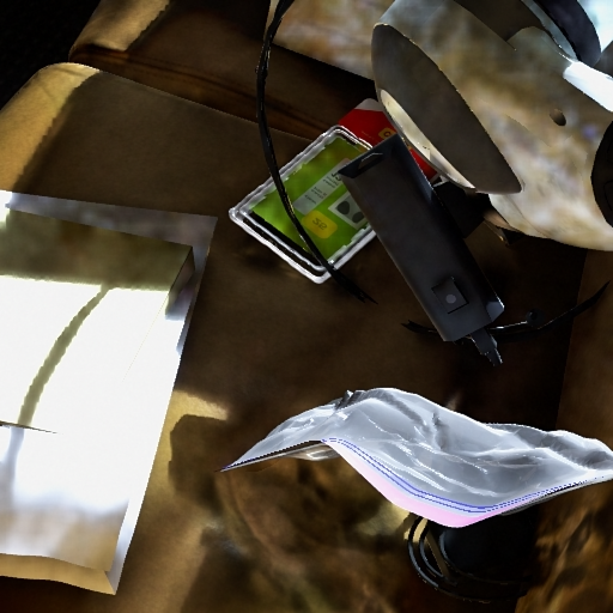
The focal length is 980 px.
- Give the depth of the clear plastic zip bag seen at x=480, y=530 relative to the camera. Give it in cm. Tell me briefly.
- It's 59.5 cm away.
- What depth would a depth sensor at the camera report for pixel x=71, y=404? Give it in cm. Tell me briefly.
- About 56.9 cm.
- Looking from the camera, how much further away is pixel x=260, y=575 than pixel x=516, y=93? Give it in cm. Tell me briefly.
- That's about 12.8 cm.
